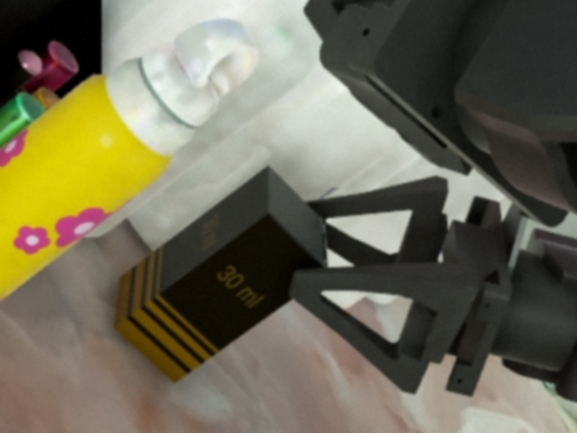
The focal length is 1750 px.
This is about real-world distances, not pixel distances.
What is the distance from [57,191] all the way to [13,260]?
0.04 m

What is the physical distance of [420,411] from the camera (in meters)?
1.17

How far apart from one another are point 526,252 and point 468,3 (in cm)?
40.8

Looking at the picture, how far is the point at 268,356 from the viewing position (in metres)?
1.02

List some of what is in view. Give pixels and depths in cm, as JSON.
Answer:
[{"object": "yellow spray bottle", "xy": [121, 154], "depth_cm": 65.2}]

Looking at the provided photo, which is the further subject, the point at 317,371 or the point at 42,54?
the point at 317,371

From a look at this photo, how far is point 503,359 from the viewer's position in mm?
915

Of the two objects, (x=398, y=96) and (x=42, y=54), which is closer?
(x=398, y=96)

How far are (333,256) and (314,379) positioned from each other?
0.09 meters

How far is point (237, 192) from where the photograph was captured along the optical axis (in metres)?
0.89

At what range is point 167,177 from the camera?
2.939 feet

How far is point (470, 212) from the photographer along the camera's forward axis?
93.1 centimetres

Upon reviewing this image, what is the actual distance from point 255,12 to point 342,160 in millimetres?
139

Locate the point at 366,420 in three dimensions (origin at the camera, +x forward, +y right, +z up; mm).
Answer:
(1086, 49, -127)

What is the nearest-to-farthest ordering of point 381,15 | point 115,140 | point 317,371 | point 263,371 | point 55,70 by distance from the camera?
point 381,15
point 115,140
point 55,70
point 263,371
point 317,371

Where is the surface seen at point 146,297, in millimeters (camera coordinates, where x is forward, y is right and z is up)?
(881, -72, -41)

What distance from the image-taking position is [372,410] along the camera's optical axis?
1.10 m

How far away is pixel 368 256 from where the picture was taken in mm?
936
